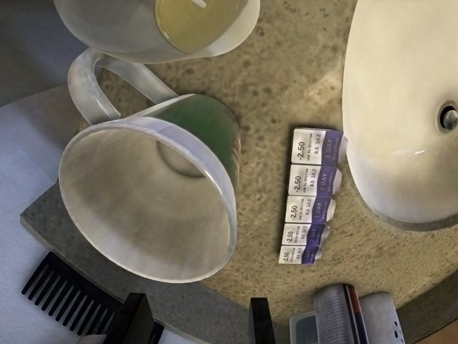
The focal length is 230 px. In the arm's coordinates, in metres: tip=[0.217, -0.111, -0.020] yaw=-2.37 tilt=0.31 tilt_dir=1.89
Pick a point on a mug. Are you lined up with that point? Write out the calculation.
Mug: pixel (154, 200)
Going straight down, the gripper lands at: (206, 273)
Gap right in the picture ≈ -0.052 m
Gap up in the picture ≈ -0.002 m
Picture right, in the arm's axes = (cos(yaw), sin(yaw)) = (cos(-2.37), sin(-2.37)) = (-0.717, -0.697)
Picture up, in the arm's axes = (-sin(yaw), cos(yaw)) = (0.697, -0.717)
Move = gap right × picture right + gap up × picture up = -0.052 × (-0.717, -0.697) + (-0.002) × (0.697, -0.717) = (0.036, 0.038) m
New position = tip + move = (0.217, -0.111) + (0.036, 0.038) = (0.253, -0.073) m
Distance to move = √(0.036² + 0.038²) = 0.052 m
Lined up (within 0.02 m)? 0.052 ≥ 0.02, so no
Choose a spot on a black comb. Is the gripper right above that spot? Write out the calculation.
Black comb: pixel (109, 304)
Going straight down, the gripper lands at: (206, 273)
Gap right in the picture ≈ -0.119 m
Gap up in the picture ≈ -0.121 m
Picture right, in the arm's axes = (cos(yaw), sin(yaw)) = (cos(-2.37), sin(-2.37)) = (-0.717, -0.697)
Picture up, in the arm's axes = (-sin(yaw), cos(yaw)) = (0.697, -0.717)
Move = gap right × picture right + gap up × picture up = -0.119 × (-0.717, -0.697) + (-0.121) × (0.697, -0.717) = (0.001, 0.170) m
New position = tip + move = (0.217, -0.111) + (0.001, 0.170) = (0.218, 0.059) m
Distance to move = √(0.001² + 0.170²) = 0.170 m
Lined up (within 0.02 m)? 0.170 ≥ 0.02, so no
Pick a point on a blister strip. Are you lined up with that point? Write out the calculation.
Blister strip: pixel (329, 144)
Going straight down, the gripper lands at: (206, 273)
Gap right in the picture ≈ 0.076 m
Gap up in the picture ≈ 0.034 m
Picture right, in the arm's axes = (cos(yaw), sin(yaw)) = (cos(-2.37), sin(-2.37)) = (-0.717, -0.697)
Picture up, in the arm's axes = (-sin(yaw), cos(yaw)) = (0.697, -0.717)
Move = gap right × picture right + gap up × picture up = 0.076 × (-0.717, -0.697) + 0.034 × (0.697, -0.717) = (-0.031, -0.077) m
New position = tip + move = (0.217, -0.111) + (-0.031, -0.077) = (0.186, -0.188) m
Distance to move = √((-0.031)² + (-0.077)²) = 0.083 m
Lined up (within 0.02 m)? 0.083 ≥ 0.02, so no
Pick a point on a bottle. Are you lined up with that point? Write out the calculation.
Bottle: pixel (334, 327)
Going straight down, the gripper lands at: (206, 273)
Gap right in the picture ≈ 0.129 m
Gap up in the picture ≈ -0.164 m
Picture right, in the arm's axes = (cos(yaw), sin(yaw)) = (cos(-2.37), sin(-2.37)) = (-0.717, -0.697)
Picture up, in the arm's axes = (-sin(yaw), cos(yaw)) = (0.697, -0.717)
Move = gap right × picture right + gap up × picture up = 0.129 × (-0.717, -0.697) + (-0.164) × (0.697, -0.717) = (-0.207, 0.028) m
New position = tip + move = (0.217, -0.111) + (-0.207, 0.028) = (0.010, -0.083) m
Distance to move = √((-0.207)² + 0.028²) = 0.209 m
Lined up (within 0.02 m)? 0.209 ≥ 0.02, so no
